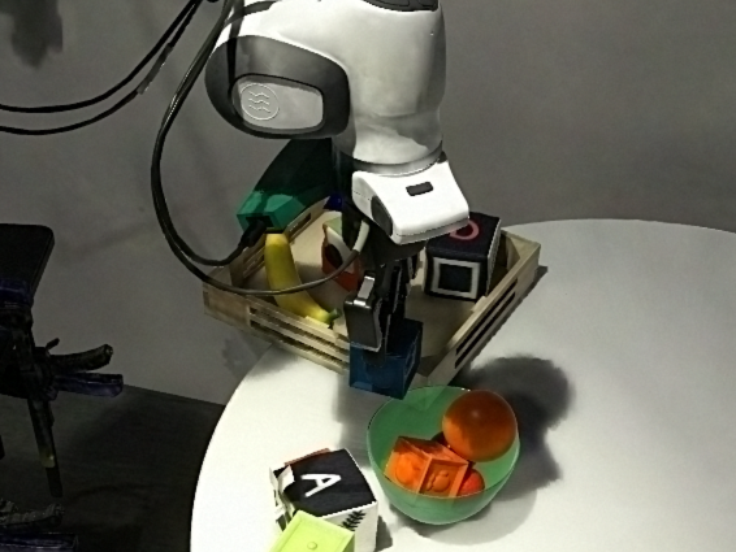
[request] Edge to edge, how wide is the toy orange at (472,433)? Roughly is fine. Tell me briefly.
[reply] Roughly 7 centimeters.
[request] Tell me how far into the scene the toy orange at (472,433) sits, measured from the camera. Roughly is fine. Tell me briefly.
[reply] I'd estimate 117 centimeters.
